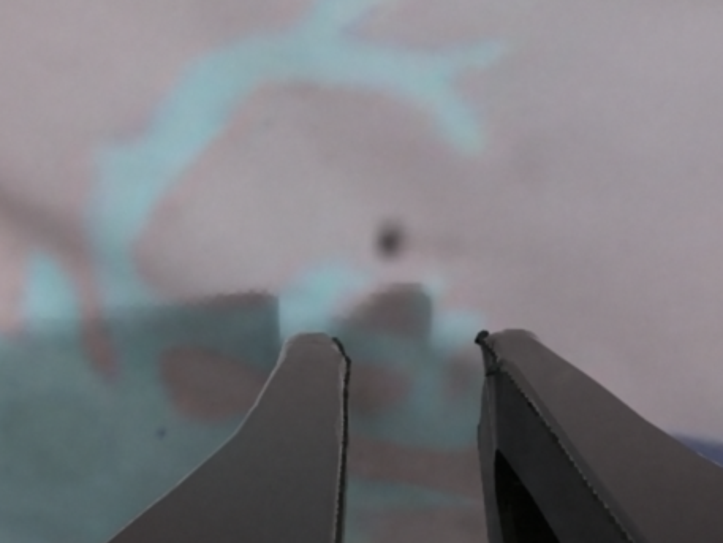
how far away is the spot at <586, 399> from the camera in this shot 105 mm
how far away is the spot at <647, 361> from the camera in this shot 170 mm
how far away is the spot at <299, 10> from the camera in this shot 140 mm
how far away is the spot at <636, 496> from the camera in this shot 84 mm
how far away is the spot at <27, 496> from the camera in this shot 177 mm
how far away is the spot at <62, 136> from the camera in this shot 145 mm
